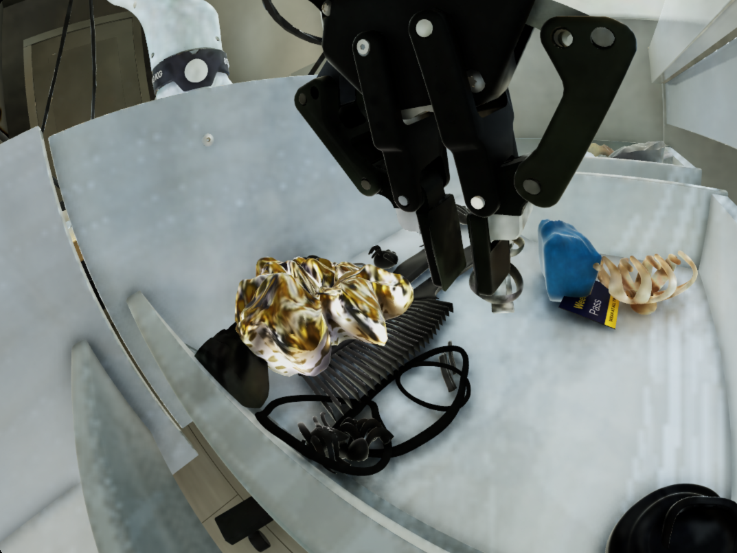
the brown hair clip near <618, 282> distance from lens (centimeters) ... 15
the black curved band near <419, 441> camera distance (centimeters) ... 13
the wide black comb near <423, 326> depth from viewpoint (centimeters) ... 19
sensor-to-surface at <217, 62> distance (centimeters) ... 35
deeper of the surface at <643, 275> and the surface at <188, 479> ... surface at <188, 479>
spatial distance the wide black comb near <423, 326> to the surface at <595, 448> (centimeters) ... 12
